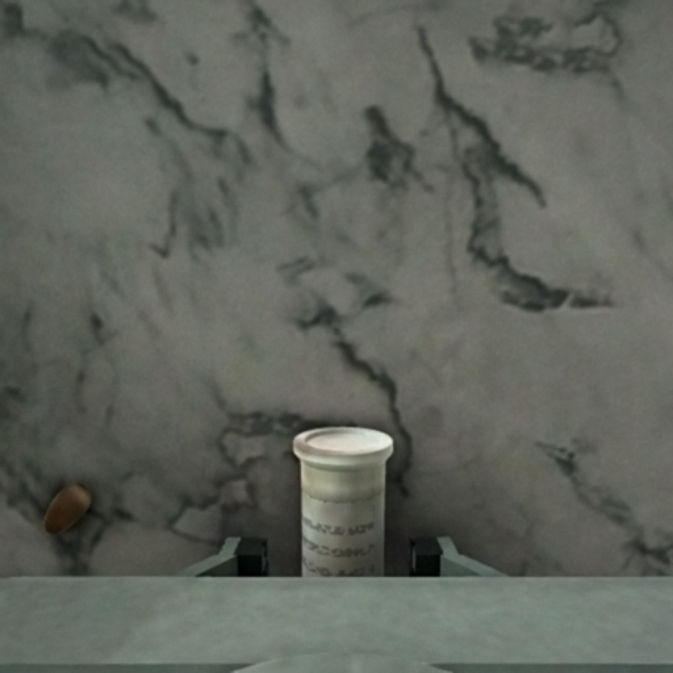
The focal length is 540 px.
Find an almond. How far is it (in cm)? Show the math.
Position in the image: (70, 496)
Edges: (44, 530), (87, 487)
Size in pixels = √((87 − 44)² + (530 − 487)²) = 61 px
Physical size ≈ 2.2 cm
Distance = focal length × physical size / size in pixels = 540 × 2.2 / 61 = 19.5 cm
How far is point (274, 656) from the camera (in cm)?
11.3
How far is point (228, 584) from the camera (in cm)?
14.1
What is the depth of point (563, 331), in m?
0.202
